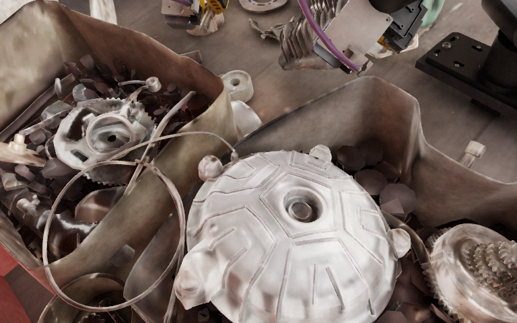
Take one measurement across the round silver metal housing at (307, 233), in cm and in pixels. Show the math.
True size ≈ 19.3 cm
Edge pixels: (186, 233), (408, 233)
Size in pixels = 408 − 186 = 222 px
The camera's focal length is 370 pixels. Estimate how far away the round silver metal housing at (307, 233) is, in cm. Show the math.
Distance = focal length × true size / size in pixels = 370 × 19.3 / 222 = 32.2 cm
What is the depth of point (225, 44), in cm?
67.7
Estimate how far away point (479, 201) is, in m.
0.364
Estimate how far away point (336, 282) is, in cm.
27.3
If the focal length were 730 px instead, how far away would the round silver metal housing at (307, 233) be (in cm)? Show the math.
Distance = focal length × true size / size in pixels = 730 × 19.3 / 222 = 63.5 cm
